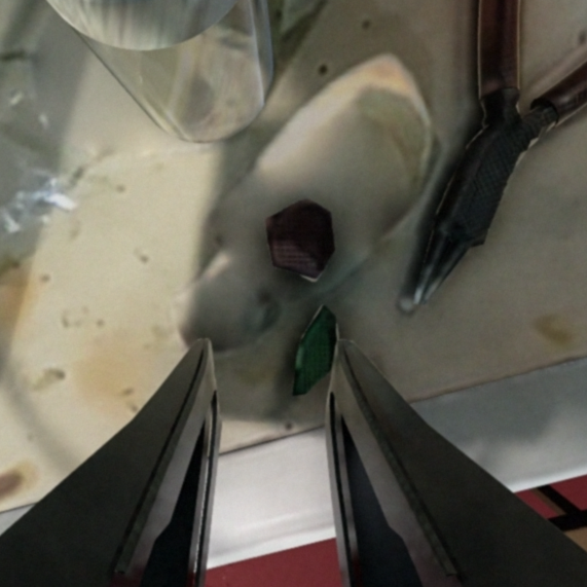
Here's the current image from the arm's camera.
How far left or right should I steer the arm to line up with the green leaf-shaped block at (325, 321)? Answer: right 0.6 inches
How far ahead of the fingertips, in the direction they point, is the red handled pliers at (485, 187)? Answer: 1.3 inches
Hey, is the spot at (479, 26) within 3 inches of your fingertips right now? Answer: no
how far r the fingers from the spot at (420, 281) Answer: 1.9 inches
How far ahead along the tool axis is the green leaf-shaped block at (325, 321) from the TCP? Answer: 0.6 inches
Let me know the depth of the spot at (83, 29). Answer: 2.7 inches
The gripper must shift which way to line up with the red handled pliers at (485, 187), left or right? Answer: right
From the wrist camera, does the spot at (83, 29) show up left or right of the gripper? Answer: left
